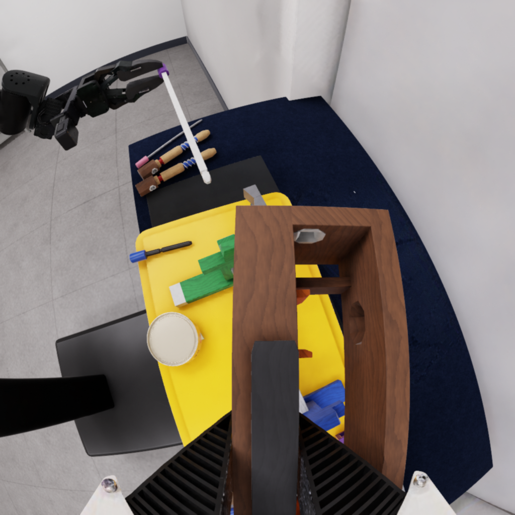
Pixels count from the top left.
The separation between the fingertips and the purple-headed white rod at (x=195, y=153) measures 29.4 cm.
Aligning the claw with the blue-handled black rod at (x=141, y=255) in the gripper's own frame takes 18.8 cm to the left and 10.3 cm up.
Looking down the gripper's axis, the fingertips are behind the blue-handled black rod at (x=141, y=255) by 25.5 cm.
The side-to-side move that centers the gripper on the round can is 10.5 cm to the left.
